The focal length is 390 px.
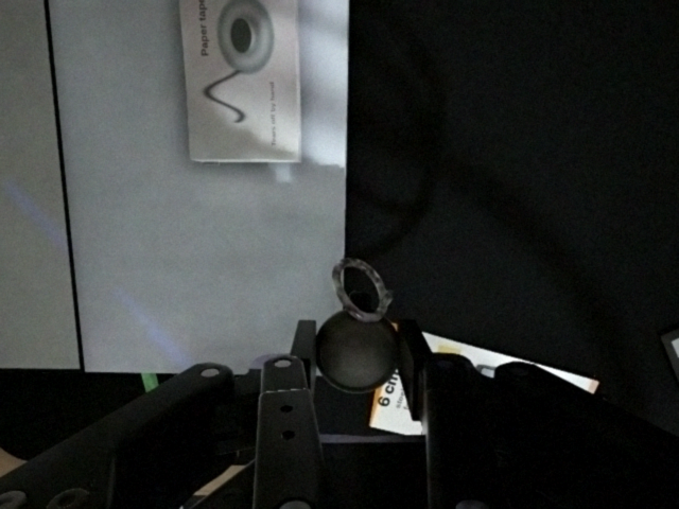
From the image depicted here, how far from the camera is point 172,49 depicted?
0.183 m

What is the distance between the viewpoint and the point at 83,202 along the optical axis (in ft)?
0.639

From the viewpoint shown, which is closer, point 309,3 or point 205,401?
point 205,401

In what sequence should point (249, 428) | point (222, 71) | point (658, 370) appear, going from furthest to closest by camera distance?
point (658, 370) > point (222, 71) > point (249, 428)

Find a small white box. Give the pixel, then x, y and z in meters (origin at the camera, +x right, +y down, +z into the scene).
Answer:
[226, 82], at (-0.049, -0.074, 0.169)

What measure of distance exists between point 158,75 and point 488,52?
161 mm

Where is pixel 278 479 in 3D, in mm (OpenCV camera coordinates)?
(-10, 36, 63)

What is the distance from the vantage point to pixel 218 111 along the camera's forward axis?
17.1 cm

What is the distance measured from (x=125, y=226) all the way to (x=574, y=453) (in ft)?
0.662

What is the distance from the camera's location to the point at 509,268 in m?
0.215

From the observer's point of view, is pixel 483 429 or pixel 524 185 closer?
pixel 483 429

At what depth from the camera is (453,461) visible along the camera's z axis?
0.218 feet

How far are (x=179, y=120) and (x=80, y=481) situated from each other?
0.162m

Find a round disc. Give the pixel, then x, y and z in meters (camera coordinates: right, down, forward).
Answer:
(346, 346), at (0.003, 0.034, 0.147)

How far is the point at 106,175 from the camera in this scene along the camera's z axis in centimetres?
19.3

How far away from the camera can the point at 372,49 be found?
0.197 meters

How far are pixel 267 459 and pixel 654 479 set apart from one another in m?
0.066

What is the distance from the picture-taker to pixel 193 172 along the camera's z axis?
0.192 meters

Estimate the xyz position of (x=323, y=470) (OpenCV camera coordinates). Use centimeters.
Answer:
(-0.3, 3.6, 6.5)
